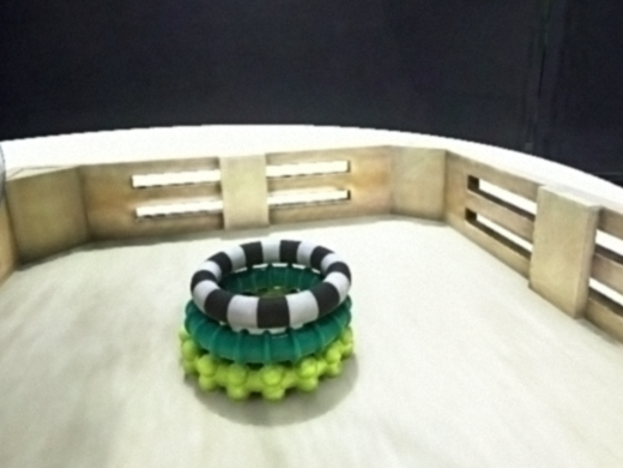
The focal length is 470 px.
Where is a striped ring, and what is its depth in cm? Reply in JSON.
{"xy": [292, 307], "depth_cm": 15.0}
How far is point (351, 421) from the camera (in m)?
0.146
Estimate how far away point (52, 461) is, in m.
0.135
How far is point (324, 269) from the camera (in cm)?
18.2
